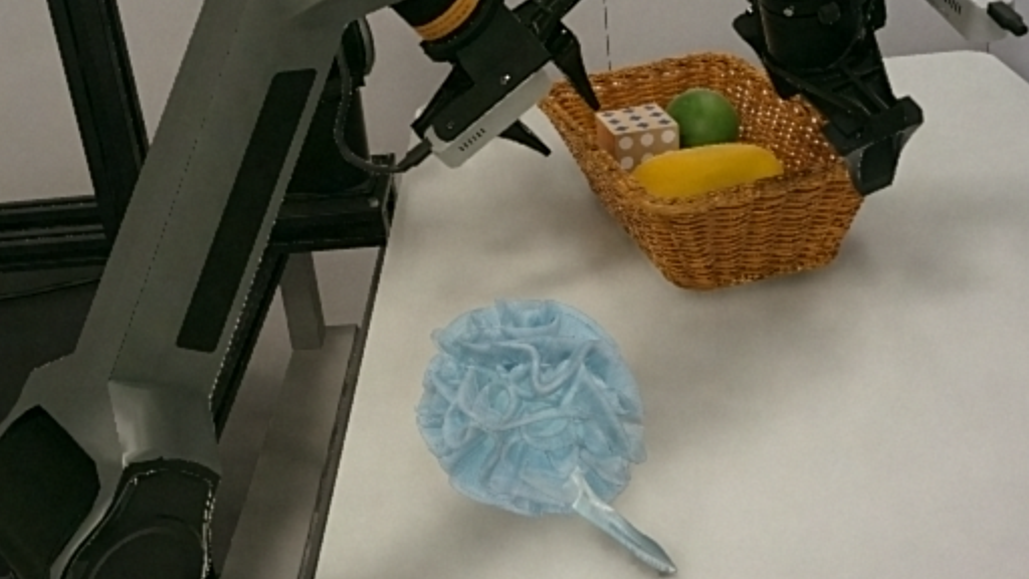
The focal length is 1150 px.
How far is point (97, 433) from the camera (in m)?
0.418
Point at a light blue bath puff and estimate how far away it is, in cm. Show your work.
Pixel: (529, 389)
Edges: (530, 516), (600, 326)
Apparent size = √((600 - 530)² + (516 - 326)²) = 202 px
Physical size ≈ 11.1 cm
Depth = focal length · physical size / apparent size = 1150 · 11.1 / 202 = 63.2 cm
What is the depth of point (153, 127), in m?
1.406
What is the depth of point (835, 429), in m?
0.683
